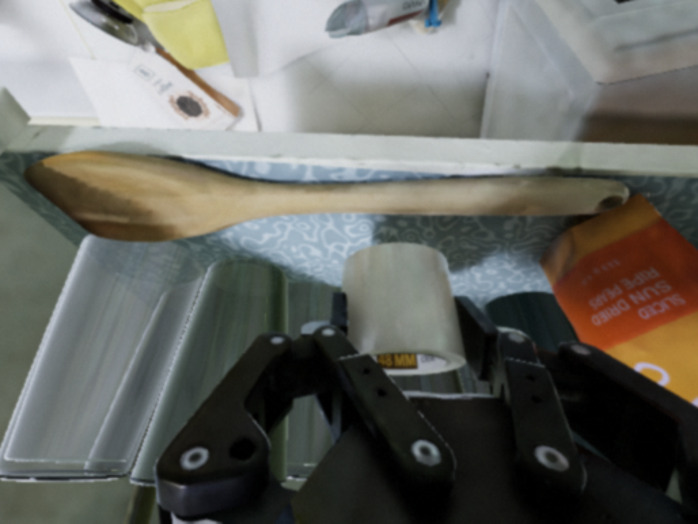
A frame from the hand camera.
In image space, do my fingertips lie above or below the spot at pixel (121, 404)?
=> In the photo, the fingertips are above the spot at pixel (121, 404).
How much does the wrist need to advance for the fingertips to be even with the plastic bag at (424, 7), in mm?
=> Around 196 millimeters forward.
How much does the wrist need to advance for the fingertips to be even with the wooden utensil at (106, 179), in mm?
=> Around 9 millimeters forward.
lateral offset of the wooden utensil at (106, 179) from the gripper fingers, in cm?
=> It's 15.0 centimeters to the left.
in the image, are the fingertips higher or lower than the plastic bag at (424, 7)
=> The fingertips are lower in the image.
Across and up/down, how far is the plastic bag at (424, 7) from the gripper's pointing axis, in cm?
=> Move 5.3 centimeters to the right and 22.0 centimeters up.
